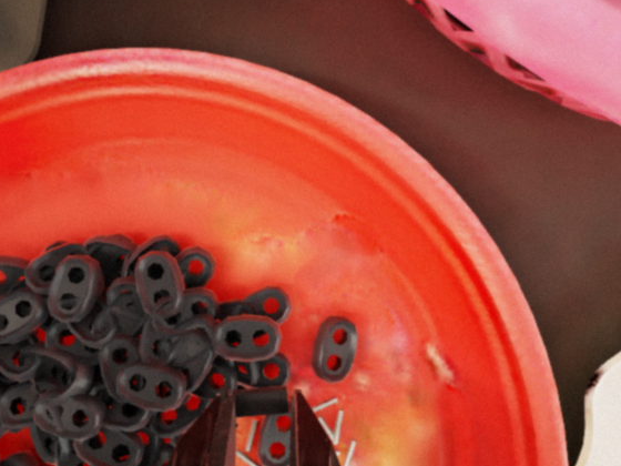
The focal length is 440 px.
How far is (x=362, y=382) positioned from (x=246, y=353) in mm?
41

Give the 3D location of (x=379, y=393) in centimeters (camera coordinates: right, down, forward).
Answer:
(2.3, 5.3, 14.7)

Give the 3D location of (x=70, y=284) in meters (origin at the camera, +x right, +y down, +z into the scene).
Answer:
(-0.075, 0.016, 0.134)

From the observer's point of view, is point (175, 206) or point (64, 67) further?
point (175, 206)

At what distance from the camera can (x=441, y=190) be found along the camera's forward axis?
0.13 meters

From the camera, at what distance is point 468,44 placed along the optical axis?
122mm

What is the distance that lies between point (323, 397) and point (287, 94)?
97 mm

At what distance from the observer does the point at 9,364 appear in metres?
0.13

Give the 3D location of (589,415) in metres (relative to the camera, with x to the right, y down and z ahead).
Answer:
(0.079, 0.052, 0.130)

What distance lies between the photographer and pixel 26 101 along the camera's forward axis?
129 mm

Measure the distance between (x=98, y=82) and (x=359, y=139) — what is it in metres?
0.08

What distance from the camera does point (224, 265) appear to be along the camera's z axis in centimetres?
14.9

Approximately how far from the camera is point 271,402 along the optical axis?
11.6 cm

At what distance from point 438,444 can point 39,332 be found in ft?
0.45

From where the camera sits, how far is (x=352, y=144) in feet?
0.43

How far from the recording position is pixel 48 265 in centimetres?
13.7

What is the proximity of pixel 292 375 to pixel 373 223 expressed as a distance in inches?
2.24

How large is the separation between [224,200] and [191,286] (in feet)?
0.10

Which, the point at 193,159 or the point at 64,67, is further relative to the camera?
the point at 193,159

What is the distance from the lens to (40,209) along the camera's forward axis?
0.485 feet
